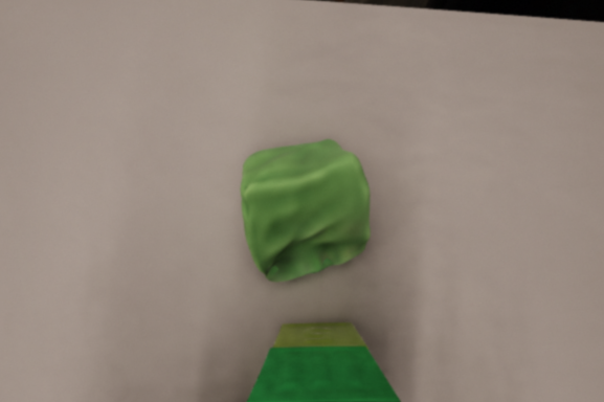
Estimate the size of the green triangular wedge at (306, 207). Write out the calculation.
Real span: about 9.6 cm
Endpoints: (296, 144), (317, 272)
Span in the image = sqrt((317 - 296)^2 + (272 - 144)^2) = 130 px
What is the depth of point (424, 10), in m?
0.22
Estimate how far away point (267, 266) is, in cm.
18.3
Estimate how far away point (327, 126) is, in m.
0.21
